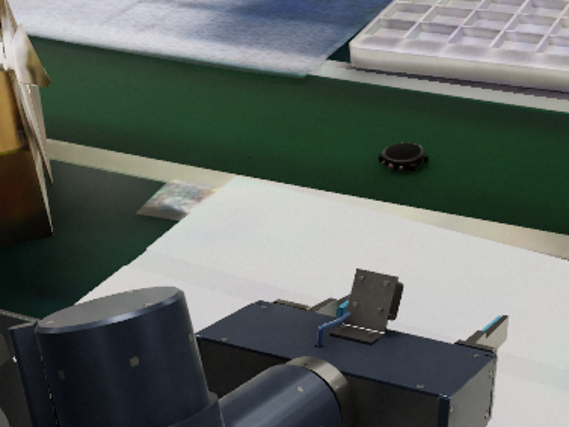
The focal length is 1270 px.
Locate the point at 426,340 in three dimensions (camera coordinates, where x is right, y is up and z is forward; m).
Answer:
(0.083, -0.074, 0.738)

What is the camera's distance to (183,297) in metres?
0.56

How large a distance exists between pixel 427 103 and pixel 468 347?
797 mm

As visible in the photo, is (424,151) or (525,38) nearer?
(424,151)

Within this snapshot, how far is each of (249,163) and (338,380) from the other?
749mm

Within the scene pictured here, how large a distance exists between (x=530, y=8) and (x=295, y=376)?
108.4 centimetres

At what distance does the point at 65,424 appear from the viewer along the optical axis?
0.56 meters

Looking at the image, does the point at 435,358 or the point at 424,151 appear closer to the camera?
the point at 435,358

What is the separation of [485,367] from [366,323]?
0.08 m

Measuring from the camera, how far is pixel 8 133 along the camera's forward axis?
1168mm

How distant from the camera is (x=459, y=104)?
4.867 ft

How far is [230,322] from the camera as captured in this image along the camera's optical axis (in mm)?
755

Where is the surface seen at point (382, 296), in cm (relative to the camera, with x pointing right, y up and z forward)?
(5.8, -4.9, 74.5)

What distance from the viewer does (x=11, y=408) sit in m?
2.13

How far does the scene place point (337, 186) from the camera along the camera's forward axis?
4.434 feet

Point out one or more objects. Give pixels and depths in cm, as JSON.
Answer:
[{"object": "white compartment tray", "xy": [458, 11], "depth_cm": 163.4}, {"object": "small plastic sleeve", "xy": [189, 198], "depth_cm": 134.7}]

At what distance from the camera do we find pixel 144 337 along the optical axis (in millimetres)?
541
